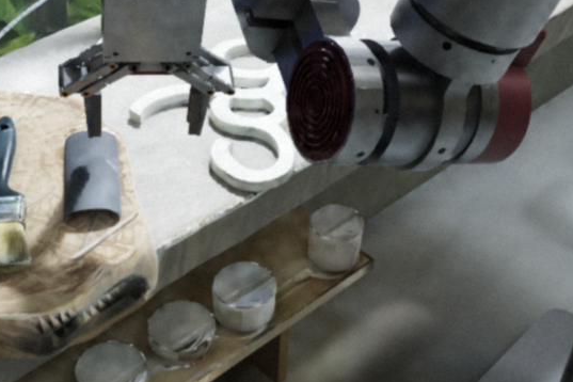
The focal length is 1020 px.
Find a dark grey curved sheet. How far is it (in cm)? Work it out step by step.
Position in the image: (88, 187)
Edges: (64, 176), (119, 176)
Apparent size = 119 - 64 = 55 px
Physical size ≈ 5.2 cm
Depth = focal length * physical size / apparent size = 1020 * 5.2 / 55 = 96.4 cm
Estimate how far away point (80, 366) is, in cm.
112.1
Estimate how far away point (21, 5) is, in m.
1.53
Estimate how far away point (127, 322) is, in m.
1.20
